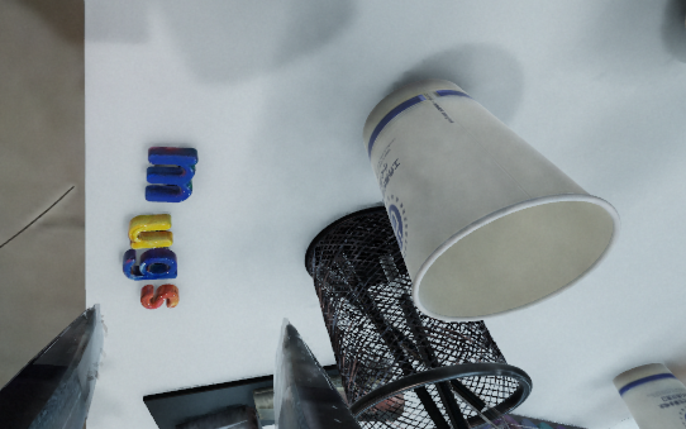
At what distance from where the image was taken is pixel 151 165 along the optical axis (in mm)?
215

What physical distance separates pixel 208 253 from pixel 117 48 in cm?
14.6

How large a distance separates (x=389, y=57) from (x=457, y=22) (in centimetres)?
3.0

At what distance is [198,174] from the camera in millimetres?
229

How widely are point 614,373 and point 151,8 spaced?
24.59 inches

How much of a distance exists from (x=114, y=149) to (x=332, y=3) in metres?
0.118

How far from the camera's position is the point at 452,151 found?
0.626 feet

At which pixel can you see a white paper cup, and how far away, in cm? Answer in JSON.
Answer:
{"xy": [514, 233], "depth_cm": 23.4}

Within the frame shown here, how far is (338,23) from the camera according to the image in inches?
7.47

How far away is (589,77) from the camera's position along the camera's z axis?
25.8cm

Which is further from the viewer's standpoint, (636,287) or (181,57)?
(636,287)

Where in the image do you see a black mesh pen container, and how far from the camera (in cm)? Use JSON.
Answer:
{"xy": [360, 223], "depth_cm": 28.2}

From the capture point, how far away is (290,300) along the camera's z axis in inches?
13.57

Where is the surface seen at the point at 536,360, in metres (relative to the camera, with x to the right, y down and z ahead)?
(0.171, 0.133, 0.540)

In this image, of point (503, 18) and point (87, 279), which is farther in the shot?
point (87, 279)

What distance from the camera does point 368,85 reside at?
0.219 m

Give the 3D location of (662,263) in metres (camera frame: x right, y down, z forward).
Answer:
(0.228, 0.030, 0.438)

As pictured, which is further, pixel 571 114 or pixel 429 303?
pixel 571 114

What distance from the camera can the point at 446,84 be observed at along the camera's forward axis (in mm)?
226
